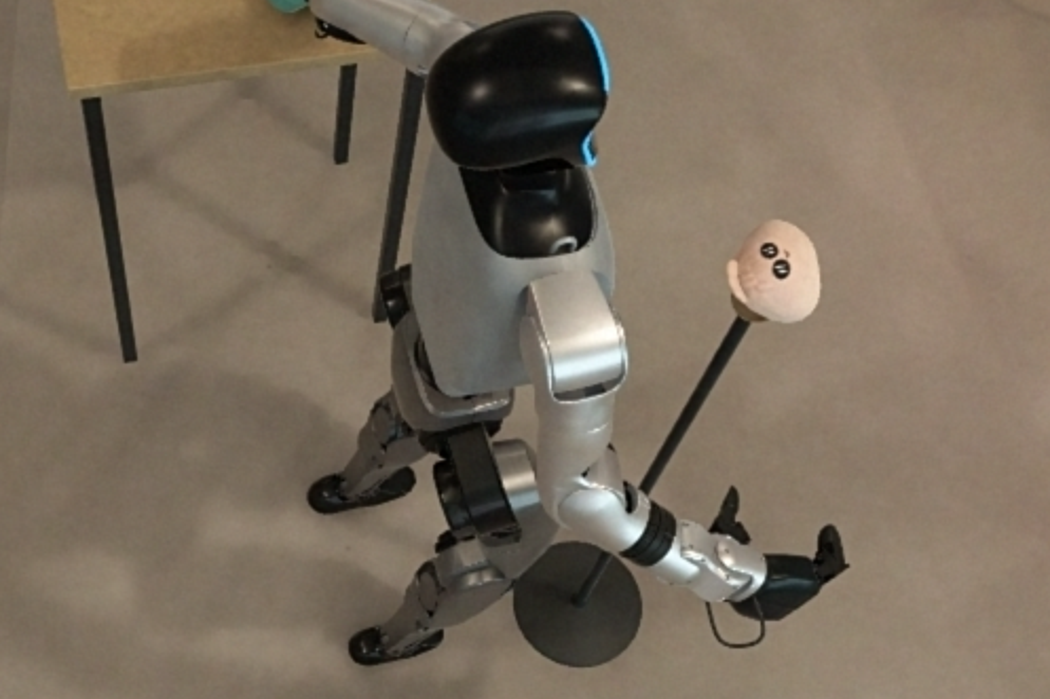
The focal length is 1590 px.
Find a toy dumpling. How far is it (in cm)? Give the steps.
Location: (791, 286)
Opposite edges: (741, 244), (817, 301)
Size in pixels = √((817 - 741)² + (301 - 244)²) = 95 px
Physical size ≈ 8.5 cm
Depth = focal length × physical size / size in pixels = 1590 × 8.5 / 95 = 142.3 cm
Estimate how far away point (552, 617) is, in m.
2.293
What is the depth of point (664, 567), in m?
1.486
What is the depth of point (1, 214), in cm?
251.9
